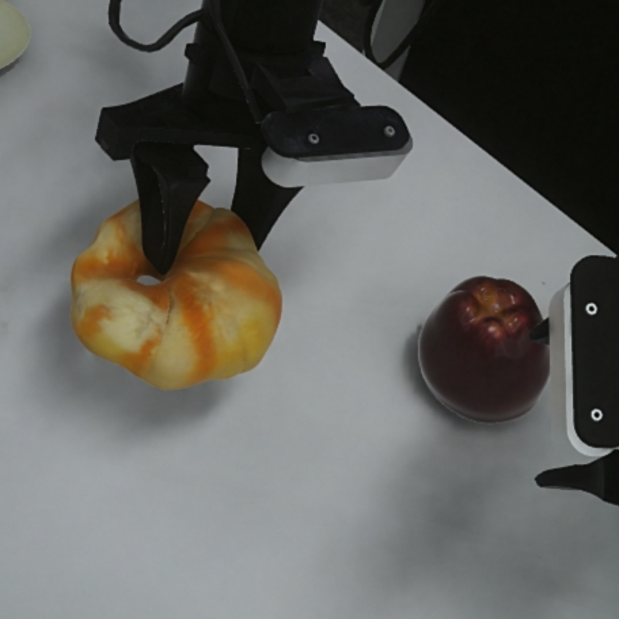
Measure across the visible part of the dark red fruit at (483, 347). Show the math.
Real span: about 8.6 cm
Edge pixels: (483, 275), (483, 423)
Apparent span = 423 - 275 = 148 px
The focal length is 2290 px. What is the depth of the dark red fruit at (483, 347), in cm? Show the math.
Distance from the camera = focal length * real span / apparent span = 2290 * 8.6 / 148 = 133.1 cm
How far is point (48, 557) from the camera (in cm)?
121.2
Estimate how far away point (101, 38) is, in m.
1.376
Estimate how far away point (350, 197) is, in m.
1.347
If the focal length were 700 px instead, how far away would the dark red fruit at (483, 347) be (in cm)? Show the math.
Distance from the camera = focal length * real span / apparent span = 700 * 8.6 / 148 = 40.7 cm
